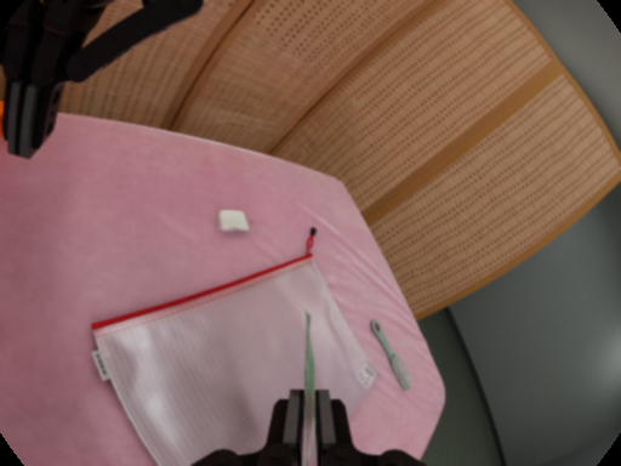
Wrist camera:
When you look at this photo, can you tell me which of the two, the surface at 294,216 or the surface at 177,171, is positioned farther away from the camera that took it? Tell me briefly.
The surface at 294,216, I'd say.
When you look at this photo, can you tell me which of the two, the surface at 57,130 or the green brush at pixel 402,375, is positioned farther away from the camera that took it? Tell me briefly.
The green brush at pixel 402,375, I'd say.
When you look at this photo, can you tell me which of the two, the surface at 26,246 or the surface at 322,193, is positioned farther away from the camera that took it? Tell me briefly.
The surface at 322,193, I'd say.
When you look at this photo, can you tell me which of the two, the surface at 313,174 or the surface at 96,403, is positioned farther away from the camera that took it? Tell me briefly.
The surface at 313,174, I'd say.
